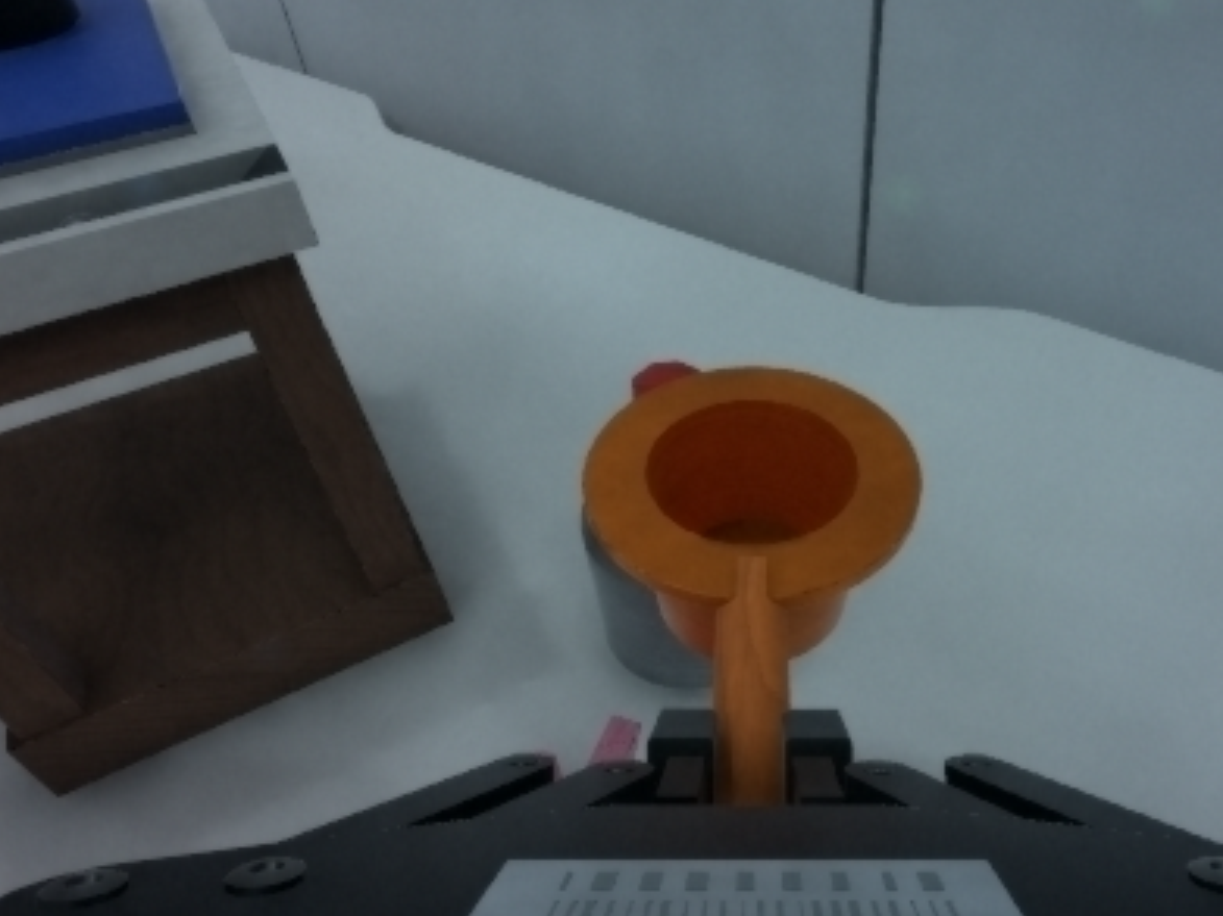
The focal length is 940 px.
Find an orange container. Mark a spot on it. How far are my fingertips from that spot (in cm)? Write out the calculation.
Where the fingertips would meet: pixel (751, 773), depth ~ 12.4 cm
Orange container: pixel (745, 495), depth ~ 17.5 cm
Ahead = object depth - fingertip depth = 17.5 - 12.4 = 5.1 cm
Right of the fingertips ~ -0.1 cm
Down from the fingertips ~ -3.4 cm
Distance = sqrt(ahead**2 + right**2 + down**2) = sqrt(5.1**2 + (-0.1)**2 + (-3.4)**2) = 6.1 cm
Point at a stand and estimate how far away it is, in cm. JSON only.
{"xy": [214, 536], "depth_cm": 26.7}
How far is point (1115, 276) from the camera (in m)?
0.350
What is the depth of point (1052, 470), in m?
0.311
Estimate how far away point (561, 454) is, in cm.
32.3
